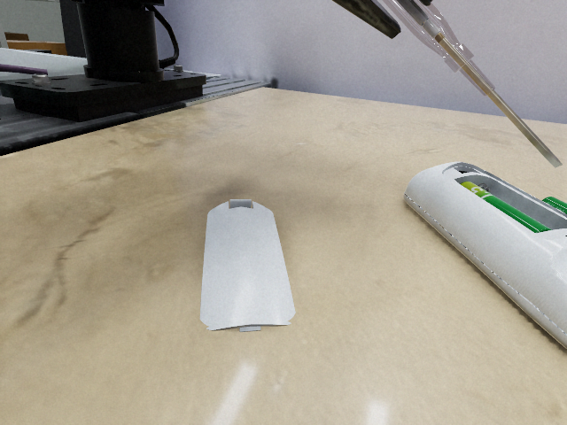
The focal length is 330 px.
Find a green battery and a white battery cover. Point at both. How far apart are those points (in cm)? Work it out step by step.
Green battery: pixel (516, 215), depth ≈ 12.1 cm
White battery cover: pixel (255, 260), depth ≈ 11.0 cm
Gap in the image plane ≈ 9.6 cm
Depth gap = 12.1 − 11.0 = 1.1 cm
Total distance = √(gap in the image plane² + depth gap²) = √(9.6² + 1.1²) = 9.7 cm
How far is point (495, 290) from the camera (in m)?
0.112
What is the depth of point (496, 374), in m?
0.082
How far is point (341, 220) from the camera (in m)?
0.149
